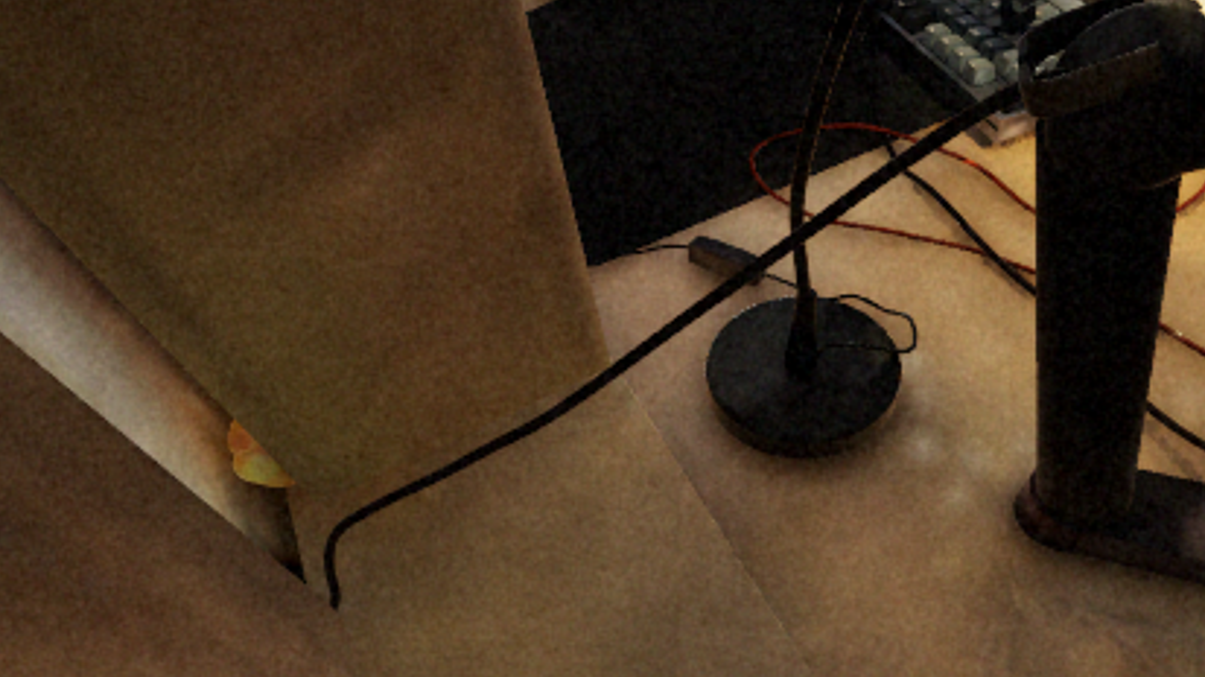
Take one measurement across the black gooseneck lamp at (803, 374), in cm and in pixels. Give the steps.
Actual size ≈ 12.0 cm
Opposite edges: (741, 312), (869, 440)
Size in pixels = √((869 - 741)² + (440 - 312)²) = 181 px
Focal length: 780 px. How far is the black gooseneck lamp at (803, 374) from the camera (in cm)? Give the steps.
Depth = focal length · actual size / size in pixels = 780 · 12.0 / 181 = 51.7 cm
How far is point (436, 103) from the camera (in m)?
0.36
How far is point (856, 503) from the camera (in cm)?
46.5
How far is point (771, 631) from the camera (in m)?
0.42
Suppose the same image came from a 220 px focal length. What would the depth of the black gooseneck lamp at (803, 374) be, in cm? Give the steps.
Depth = focal length · actual size / size in pixels = 220 · 12.0 / 181 = 14.6 cm
